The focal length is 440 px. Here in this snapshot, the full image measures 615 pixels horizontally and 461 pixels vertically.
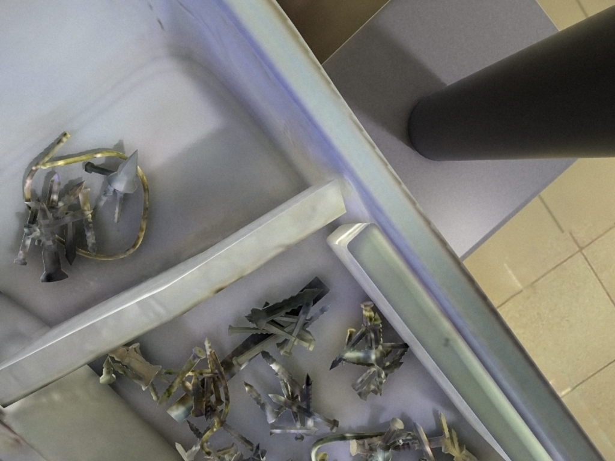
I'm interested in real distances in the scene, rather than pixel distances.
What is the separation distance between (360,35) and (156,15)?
73.7 centimetres

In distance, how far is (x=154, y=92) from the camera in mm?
178

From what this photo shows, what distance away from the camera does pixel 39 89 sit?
0.507ft

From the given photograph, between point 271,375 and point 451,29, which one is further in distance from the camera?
point 451,29

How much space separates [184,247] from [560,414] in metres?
0.15

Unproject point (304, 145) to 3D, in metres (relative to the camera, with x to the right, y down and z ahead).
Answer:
(-0.001, -0.028, 0.147)

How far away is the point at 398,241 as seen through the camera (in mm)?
134

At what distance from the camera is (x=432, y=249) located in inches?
5.11

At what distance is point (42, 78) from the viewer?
151 millimetres

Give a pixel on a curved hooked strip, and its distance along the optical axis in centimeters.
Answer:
[40, 161], 17.7 centimeters

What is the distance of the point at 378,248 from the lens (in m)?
0.14

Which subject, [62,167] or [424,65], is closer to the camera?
[62,167]

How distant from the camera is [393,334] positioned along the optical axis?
0.20 meters

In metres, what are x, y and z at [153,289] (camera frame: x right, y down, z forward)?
(-0.052, 0.020, 0.150)

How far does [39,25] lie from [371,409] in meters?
0.20

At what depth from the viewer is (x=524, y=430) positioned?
0.15 m

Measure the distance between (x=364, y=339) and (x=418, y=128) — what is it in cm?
64.3

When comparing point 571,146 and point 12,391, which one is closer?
point 12,391
